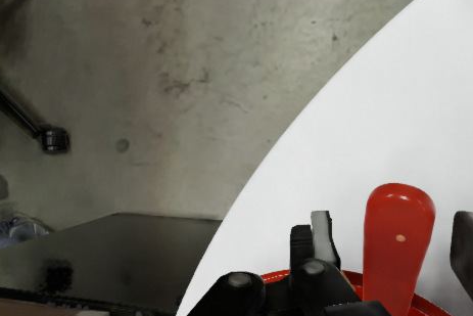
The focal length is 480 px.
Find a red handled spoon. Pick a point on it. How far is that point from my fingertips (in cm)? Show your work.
Where the fingertips would meet: pixel (388, 236), depth ≈ 16.6 cm
Red handled spoon: pixel (389, 236), depth ≈ 15.3 cm
Ahead = object depth - fingertip depth = 15.3 - 16.6 = -1.3 cm
Right of the fingertips ≈ -0.3 cm
Down from the fingertips ≈ -0.2 cm
Total distance = √(ahead² + right² + down²) = √((-1.3)² + (-0.3)² + (-0.2)²) = 1.3 cm
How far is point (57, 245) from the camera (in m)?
0.830
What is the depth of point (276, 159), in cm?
25.5
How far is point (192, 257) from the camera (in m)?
0.763
